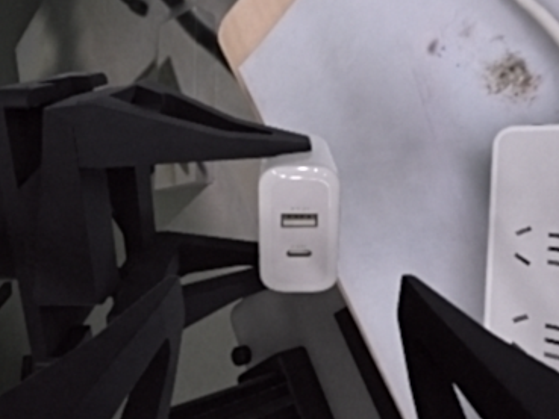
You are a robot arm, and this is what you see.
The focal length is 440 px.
the white wall charger at (311, 197) or the spot at pixel (540, 152) nearer camera - The white wall charger at (311, 197).
the spot at pixel (255, 248) or the spot at pixel (420, 144) nearer camera - The spot at pixel (255, 248).
the spot at pixel (231, 407) or the spot at pixel (106, 386) nearer camera - The spot at pixel (106, 386).
the spot at pixel (420, 144) distance from the white wall charger at (311, 197) - 16.7 centimetres.
